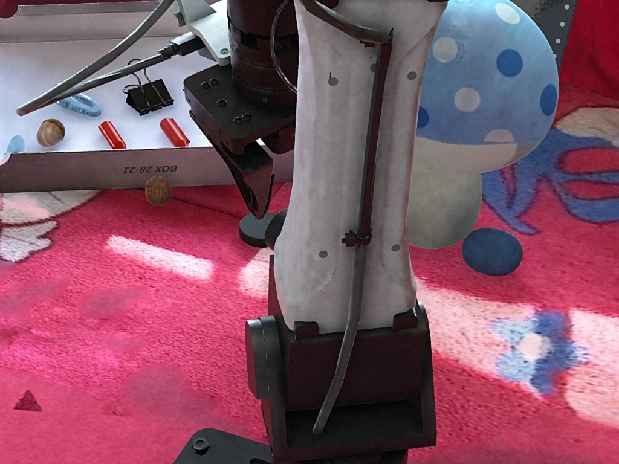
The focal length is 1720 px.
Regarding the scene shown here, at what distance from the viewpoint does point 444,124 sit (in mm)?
1065

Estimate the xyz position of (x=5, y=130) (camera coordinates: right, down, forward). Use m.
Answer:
(-0.218, -0.073, 1.236)

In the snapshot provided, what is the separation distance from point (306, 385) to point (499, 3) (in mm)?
346

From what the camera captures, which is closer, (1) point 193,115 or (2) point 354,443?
(2) point 354,443

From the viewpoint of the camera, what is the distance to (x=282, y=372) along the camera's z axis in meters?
0.841

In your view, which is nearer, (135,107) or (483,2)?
(483,2)

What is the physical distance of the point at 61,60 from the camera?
1.317 m

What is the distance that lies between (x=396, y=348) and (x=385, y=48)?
179mm

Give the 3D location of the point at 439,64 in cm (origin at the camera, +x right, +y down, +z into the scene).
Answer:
(8.0, -10.3, 105.5)

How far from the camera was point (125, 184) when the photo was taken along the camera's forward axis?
118.3cm

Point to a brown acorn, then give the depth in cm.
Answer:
(55, 134), 121.1 cm

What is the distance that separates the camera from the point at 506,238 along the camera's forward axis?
110.7 centimetres

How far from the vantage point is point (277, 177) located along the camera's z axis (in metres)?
1.192

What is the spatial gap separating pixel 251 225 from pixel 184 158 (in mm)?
73

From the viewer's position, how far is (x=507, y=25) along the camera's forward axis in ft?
3.479

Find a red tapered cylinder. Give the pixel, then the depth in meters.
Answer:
(175, 136), 1.218 meters

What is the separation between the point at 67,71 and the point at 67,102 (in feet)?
0.161

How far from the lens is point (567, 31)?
1299mm

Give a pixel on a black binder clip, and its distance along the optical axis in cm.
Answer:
[145,96], 125.9 cm
